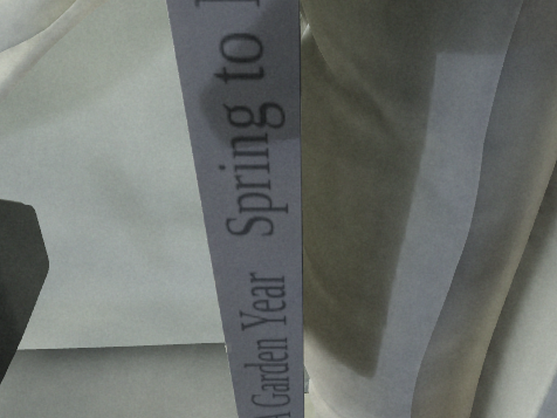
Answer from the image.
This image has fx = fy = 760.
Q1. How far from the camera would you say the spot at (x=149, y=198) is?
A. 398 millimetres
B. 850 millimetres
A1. B

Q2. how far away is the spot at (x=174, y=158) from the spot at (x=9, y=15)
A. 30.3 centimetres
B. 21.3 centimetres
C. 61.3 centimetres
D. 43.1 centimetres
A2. D

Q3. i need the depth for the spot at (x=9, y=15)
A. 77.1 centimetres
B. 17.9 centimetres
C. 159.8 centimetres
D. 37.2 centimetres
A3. D

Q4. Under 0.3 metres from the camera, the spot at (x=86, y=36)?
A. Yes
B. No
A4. B

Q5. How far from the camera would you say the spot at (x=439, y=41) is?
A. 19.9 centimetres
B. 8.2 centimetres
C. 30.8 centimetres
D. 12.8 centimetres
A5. D

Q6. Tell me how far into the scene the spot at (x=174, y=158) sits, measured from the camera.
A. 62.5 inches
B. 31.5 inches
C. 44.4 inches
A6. B

